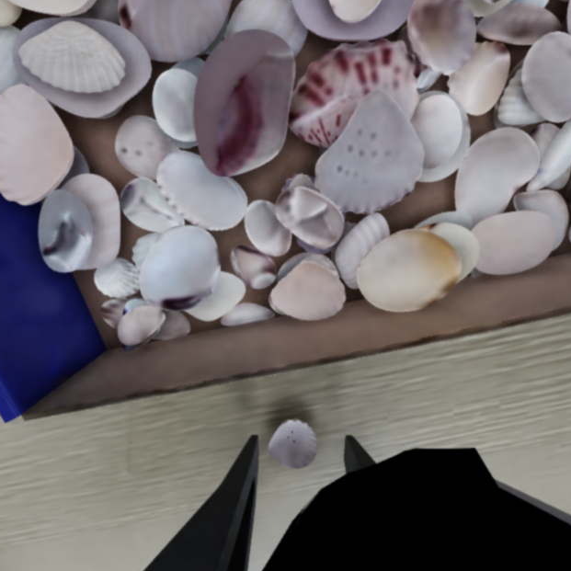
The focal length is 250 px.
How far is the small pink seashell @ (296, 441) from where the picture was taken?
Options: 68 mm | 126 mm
126 mm
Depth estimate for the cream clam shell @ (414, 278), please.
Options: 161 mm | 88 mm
88 mm
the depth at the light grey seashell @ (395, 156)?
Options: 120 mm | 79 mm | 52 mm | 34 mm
79 mm
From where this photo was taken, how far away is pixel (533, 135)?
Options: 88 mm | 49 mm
88 mm
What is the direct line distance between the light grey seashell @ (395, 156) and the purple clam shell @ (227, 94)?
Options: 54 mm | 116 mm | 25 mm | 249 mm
54 mm
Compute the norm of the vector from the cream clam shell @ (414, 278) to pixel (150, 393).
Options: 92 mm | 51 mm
92 mm
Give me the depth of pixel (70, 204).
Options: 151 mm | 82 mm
82 mm
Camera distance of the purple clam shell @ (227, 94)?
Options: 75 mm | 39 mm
75 mm
